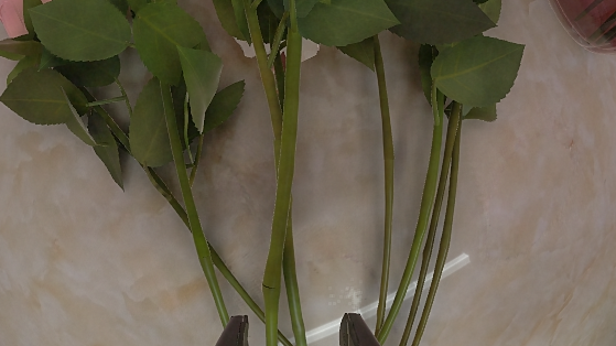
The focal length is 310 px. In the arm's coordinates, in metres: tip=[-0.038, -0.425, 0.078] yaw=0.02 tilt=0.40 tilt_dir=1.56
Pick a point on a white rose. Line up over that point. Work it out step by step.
White rose: pixel (386, 134)
Spot straight below the gripper: (294, 291)
Error right in the picture ≈ 0.039 m
Error up in the picture ≈ 0.066 m
Picture right, in the arm's axes = (cos(yaw), sin(yaw)) = (cos(0.02), sin(0.02)) = (1.000, 0.020)
Picture up, in the arm's axes = (-sin(yaw), cos(yaw)) = (-0.020, 1.000)
Move = error right * picture right + error up * picture up = 0.039 * (1.000, 0.020) + 0.066 * (-0.020, 1.000) = (0.038, 0.067) m
New position = tip + move = (-0.038, -0.425) + (0.038, 0.067) = (0.000, -0.358) m
Length of the move = sqrt(0.038^2 + 0.067^2) = 0.077 m
Lined up already (within 0.02 m)? 0.077 >= 0.02, so no
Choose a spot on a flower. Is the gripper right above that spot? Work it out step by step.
Flower: pixel (474, 114)
Spot straight below the gripper: (294, 291)
Error right in the picture ≈ 0.097 m
Error up in the picture ≈ 0.080 m
Picture right, in the arm's axes = (cos(yaw), sin(yaw)) = (cos(0.02), sin(0.02)) = (1.000, 0.020)
Picture up, in the arm's axes = (-sin(yaw), cos(yaw)) = (-0.020, 1.000)
Move = error right * picture right + error up * picture up = 0.097 * (1.000, 0.020) + 0.080 * (-0.020, 1.000) = (0.095, 0.082) m
New position = tip + move = (-0.038, -0.425) + (0.095, 0.082) = (0.057, -0.343) m
Length of the move = sqrt(0.095^2 + 0.082^2) = 0.125 m
Lined up (within 0.02 m)? 0.125 >= 0.02, so no
